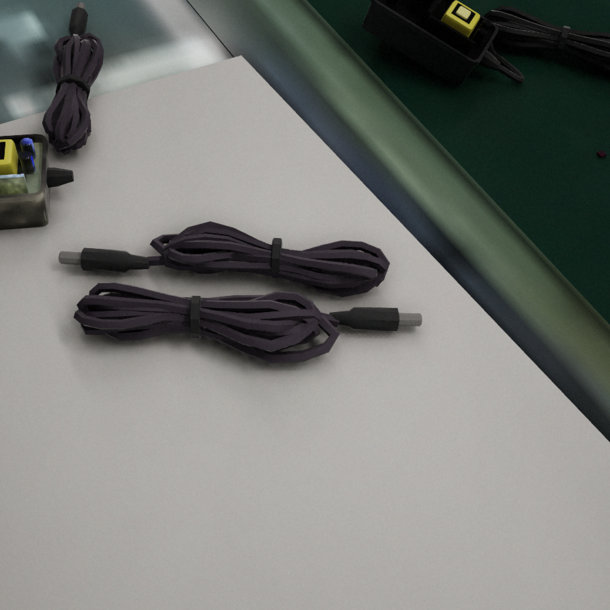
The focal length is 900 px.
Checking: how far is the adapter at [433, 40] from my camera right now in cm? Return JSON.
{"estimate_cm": 48.8}
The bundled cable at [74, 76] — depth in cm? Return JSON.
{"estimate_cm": 44.7}
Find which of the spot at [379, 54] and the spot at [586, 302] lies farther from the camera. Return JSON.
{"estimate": "spot at [379, 54]"}
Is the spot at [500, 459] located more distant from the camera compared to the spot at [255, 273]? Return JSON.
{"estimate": false}
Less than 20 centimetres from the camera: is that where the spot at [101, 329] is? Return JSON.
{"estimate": false}
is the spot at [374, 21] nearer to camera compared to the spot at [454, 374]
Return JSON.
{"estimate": false}
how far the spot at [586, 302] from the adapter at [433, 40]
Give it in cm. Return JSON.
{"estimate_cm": 17.7}
